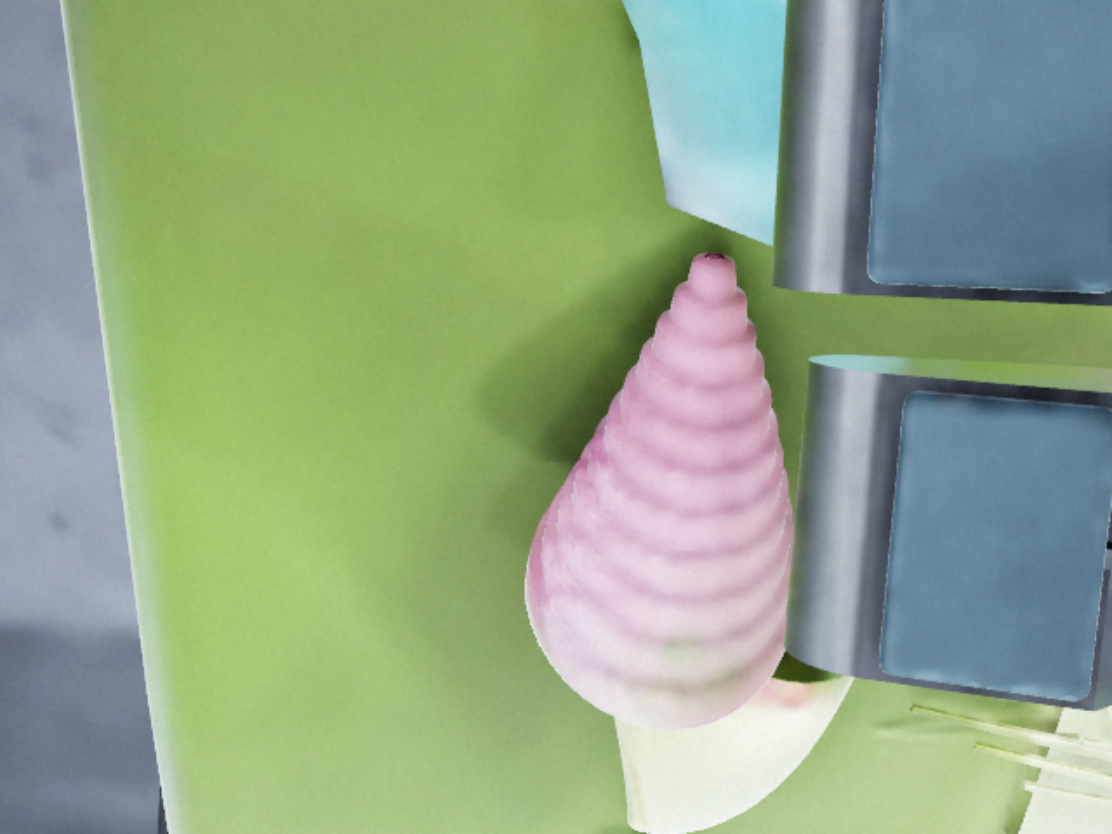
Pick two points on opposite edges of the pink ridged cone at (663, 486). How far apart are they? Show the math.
Physical span ≈ 6.5 cm
Opposite edges: (646, 727), (679, 283)
Span in the image = √((679 − 646)² + (727 − 283)²) = 445 px
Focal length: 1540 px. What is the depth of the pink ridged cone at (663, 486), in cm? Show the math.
Distance = focal length × physical span ÷ span in the image = 1540 × 6.5 ÷ 445 = 22.5 cm
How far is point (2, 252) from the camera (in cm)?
124.2
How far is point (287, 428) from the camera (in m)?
0.247
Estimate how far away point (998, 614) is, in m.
0.115
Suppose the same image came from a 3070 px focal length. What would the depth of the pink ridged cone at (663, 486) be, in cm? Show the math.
Distance = focal length × physical span ÷ span in the image = 3070 × 6.5 ÷ 445 = 44.8 cm
